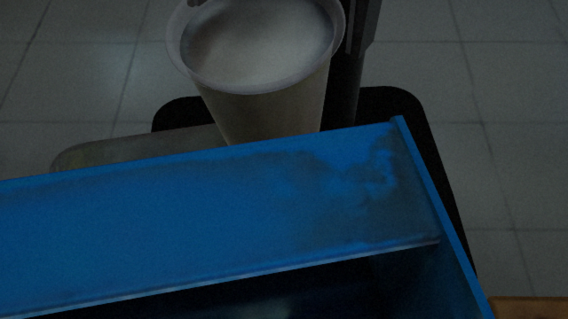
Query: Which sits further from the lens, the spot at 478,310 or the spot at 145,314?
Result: Measured from the camera, the farther of the spot at 145,314 and the spot at 478,310 is the spot at 145,314.
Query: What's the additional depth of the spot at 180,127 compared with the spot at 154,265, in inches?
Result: With the spot at 154,265 set to zero depth, the spot at 180,127 sits at 37.3 in.
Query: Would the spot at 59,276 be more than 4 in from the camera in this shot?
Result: yes
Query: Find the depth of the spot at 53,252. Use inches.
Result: The range from the camera to the spot at 53,252 is 5.3 in.
